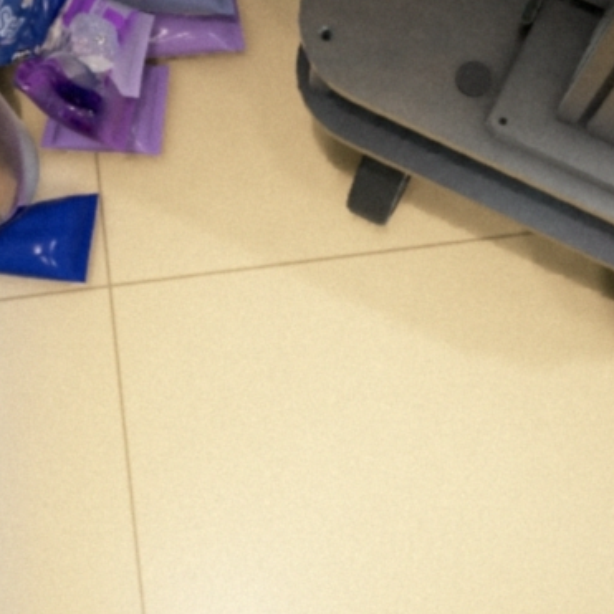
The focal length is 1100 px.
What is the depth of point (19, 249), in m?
1.111
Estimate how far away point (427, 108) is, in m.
0.845
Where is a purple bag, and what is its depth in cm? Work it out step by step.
Position in the image: (121, 30)
Edges: (61, 23), (143, 57)
Size in the image = sqrt((143 - 61)**2 + (57 - 23)**2) = 89 px
Real size ~ 9.4 cm
Depth = focal length * real size / size in the image = 1100 * 9.4 / 89 = 116.2 cm
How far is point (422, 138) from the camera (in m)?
0.930
